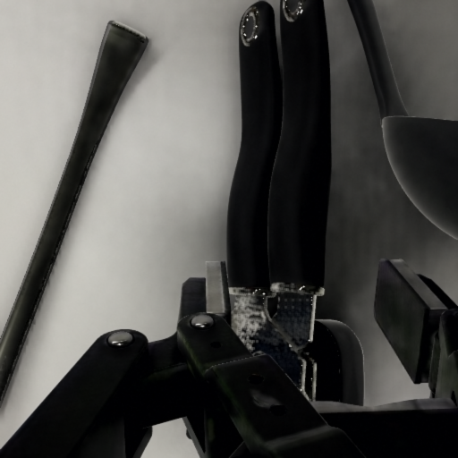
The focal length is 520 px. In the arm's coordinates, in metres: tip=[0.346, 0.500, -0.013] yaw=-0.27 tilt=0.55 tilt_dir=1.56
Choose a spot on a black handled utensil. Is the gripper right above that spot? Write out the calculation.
Black handled utensil: pixel (292, 175)
Where the gripper would land: (298, 290)
Gap right in the picture ~ 0.000 m
Gap up in the picture ~ 0.042 m
Picture right, in the arm's axes = (cos(yaw), sin(yaw)) = (cos(-0.27), sin(-0.27)) = (0.964, -0.267)
Picture up, in the arm's axes = (-sin(yaw), cos(yaw)) = (0.267, 0.964)
Move = gap right * picture right + gap up * picture up = 0.000 * (0.964, -0.267) + 0.042 * (0.267, 0.964) = (0.011, 0.040) m
Target = tip + move = (0.346, 0.500) + (0.011, 0.040) = (0.357, 0.540) m
Length of the move = sqrt(0.011**2 + 0.040**2) = 0.041 m
Lined up (within 0.02 m)? 0.041 >= 0.02, so no
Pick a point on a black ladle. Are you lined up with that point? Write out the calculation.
Black ladle: pixel (415, 145)
Where the gripper would land: (298, 290)
Gap right in the picture ~ 0.038 m
Gap up in the picture ~ 0.043 m
Picture right, in the arm's axes = (cos(yaw), sin(yaw)) = (cos(-0.27), sin(-0.27)) = (0.964, -0.267)
Picture up, in the arm's axes = (-sin(yaw), cos(yaw)) = (0.267, 0.964)
Move = gap right * picture right + gap up * picture up = 0.038 * (0.964, -0.267) + 0.043 * (0.267, 0.964) = (0.048, 0.031) m
Target = tip + move = (0.346, 0.500) + (0.048, 0.031) = (0.394, 0.531) m
Length of the move = sqrt(0.048**2 + 0.031**2) = 0.057 m
Lined up (within 0.02 m)? 0.057 >= 0.02, so no
